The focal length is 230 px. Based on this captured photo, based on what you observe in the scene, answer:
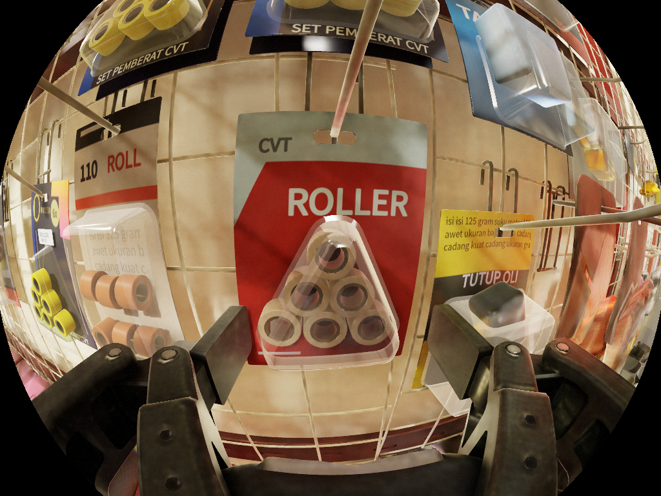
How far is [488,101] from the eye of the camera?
0.068m

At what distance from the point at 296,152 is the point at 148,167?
2.48 inches

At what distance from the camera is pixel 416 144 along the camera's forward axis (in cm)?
8.7

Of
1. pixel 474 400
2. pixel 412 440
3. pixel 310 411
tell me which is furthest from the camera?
pixel 412 440

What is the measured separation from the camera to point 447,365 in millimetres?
71

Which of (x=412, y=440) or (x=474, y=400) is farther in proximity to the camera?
(x=412, y=440)

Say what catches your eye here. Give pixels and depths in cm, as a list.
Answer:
- wire rack [450, 159]: 9.3 cm
- blue pack [506, 86]: 5.9 cm

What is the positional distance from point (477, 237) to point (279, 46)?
5.00 inches

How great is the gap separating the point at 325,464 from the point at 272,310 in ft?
0.206

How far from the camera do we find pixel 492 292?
9.0 cm

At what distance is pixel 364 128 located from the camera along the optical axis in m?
0.083

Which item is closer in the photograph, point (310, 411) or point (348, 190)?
point (348, 190)

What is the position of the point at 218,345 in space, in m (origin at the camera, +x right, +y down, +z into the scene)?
(-0.035, 0.030, 0.061)

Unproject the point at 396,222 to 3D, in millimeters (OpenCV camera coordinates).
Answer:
(28, -11, 94)

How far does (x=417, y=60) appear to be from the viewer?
0.251 ft

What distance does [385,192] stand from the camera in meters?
0.090

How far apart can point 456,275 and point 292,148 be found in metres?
0.095

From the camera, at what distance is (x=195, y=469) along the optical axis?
0.053 ft
